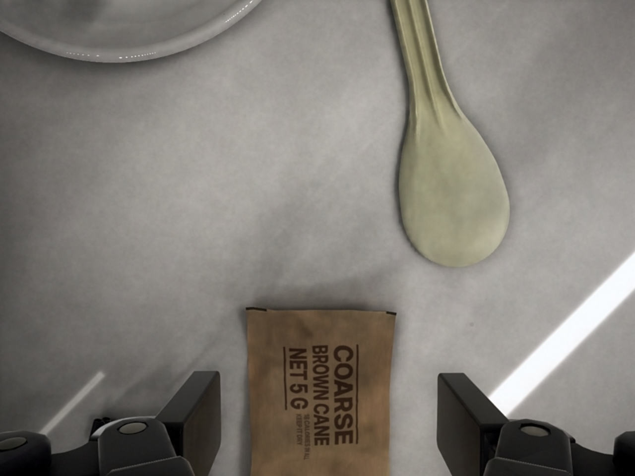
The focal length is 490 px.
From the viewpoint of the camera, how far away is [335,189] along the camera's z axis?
16.3 centimetres

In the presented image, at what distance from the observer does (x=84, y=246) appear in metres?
0.162

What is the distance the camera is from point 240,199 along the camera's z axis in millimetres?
162

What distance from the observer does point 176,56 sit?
0.525ft

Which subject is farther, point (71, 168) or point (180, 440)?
point (71, 168)

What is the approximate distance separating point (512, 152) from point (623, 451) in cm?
10.3

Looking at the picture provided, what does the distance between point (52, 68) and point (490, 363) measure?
17.4 cm

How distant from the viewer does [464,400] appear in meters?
0.113

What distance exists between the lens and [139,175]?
0.161m

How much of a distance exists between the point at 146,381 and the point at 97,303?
0.031m

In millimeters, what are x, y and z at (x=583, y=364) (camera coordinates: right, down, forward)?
(90, 43, 167)

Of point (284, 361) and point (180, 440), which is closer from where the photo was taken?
point (180, 440)

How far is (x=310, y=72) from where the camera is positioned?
16.1cm

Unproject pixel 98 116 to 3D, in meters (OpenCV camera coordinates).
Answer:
(-0.071, -0.040, 0.160)

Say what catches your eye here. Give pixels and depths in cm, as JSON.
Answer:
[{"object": "brown paper packet", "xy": [344, 412], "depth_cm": 16.1}, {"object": "plastic spoon", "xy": [450, 221], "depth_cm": 15.6}]

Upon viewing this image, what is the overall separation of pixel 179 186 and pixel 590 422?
160mm

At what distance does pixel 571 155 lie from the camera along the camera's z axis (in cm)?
16.4
